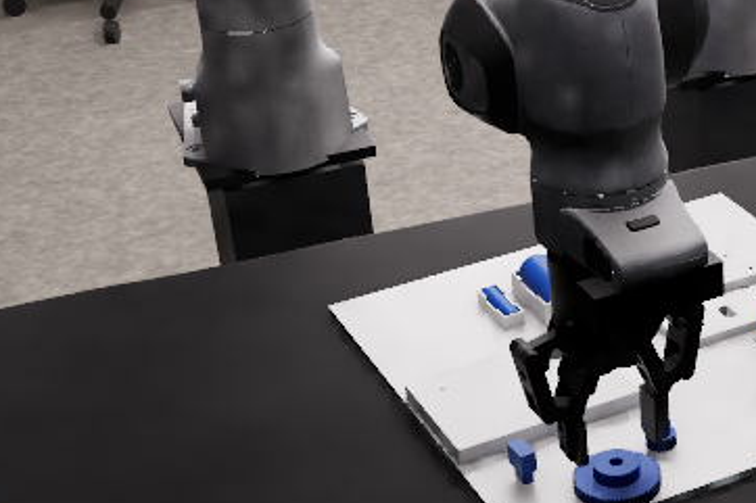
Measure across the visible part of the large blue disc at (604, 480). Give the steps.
Physical span ≈ 6.3 cm
Endpoints: (572, 480), (662, 480)
Apparent span = 662 - 572 = 90 px
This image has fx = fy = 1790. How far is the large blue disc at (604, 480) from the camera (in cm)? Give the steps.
Depth = focal length × physical span / apparent span = 1790 × 6.3 / 90 = 125.3 cm
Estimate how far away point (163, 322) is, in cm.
151.1
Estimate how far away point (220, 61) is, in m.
1.698
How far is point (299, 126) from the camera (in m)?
1.727
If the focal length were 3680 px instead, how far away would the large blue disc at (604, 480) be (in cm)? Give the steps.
Depth = focal length × physical span / apparent span = 3680 × 6.3 / 90 = 257.6 cm
